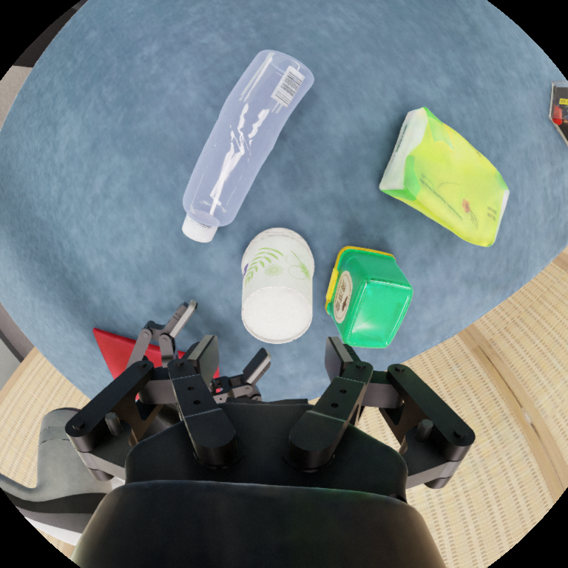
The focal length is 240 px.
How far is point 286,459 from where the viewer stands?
0.053 metres

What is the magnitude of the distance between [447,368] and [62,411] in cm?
86.3

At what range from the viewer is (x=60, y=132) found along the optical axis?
16.5 cm

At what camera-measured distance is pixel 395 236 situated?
9.82 inches

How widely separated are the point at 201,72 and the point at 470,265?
402 mm

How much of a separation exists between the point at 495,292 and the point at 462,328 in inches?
3.41

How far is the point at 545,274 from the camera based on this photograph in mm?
477

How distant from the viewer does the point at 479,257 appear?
26.1 centimetres

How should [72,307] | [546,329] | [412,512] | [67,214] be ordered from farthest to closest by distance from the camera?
[546,329] → [72,307] → [67,214] → [412,512]

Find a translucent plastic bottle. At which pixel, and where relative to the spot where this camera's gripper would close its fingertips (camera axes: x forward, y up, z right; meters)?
[224,174], offset (0.019, 0.126, -0.038)

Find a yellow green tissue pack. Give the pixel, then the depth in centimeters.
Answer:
(476,200), 18.2 centimeters

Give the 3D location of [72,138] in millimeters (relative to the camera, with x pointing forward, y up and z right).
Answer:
(173, 178, -260)

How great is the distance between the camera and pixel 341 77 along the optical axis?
16.6 cm

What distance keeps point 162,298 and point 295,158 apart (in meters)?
0.233

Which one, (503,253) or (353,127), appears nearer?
(353,127)

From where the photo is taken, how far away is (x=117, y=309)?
29.6 centimetres

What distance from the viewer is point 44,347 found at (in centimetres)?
35.6

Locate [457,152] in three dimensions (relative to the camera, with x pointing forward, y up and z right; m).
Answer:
(0.164, 0.126, 0.167)

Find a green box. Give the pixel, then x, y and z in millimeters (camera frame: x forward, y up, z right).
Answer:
[368, 292], at (204, -8, 75)

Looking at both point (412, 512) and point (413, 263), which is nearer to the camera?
point (412, 512)
